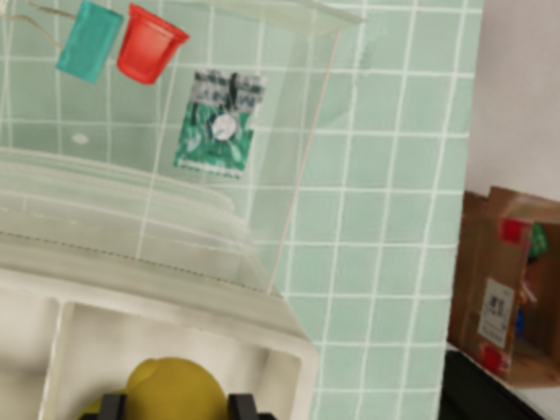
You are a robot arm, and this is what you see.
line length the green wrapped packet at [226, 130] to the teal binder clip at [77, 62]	0.077 m
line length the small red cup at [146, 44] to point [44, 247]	0.095 m
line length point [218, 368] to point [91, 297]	0.071 m
